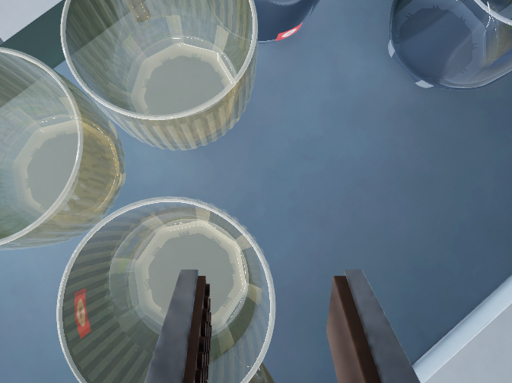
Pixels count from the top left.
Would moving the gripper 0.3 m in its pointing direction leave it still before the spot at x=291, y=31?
no
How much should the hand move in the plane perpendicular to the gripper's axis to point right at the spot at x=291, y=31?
0.025 m to the right, 0.039 m up
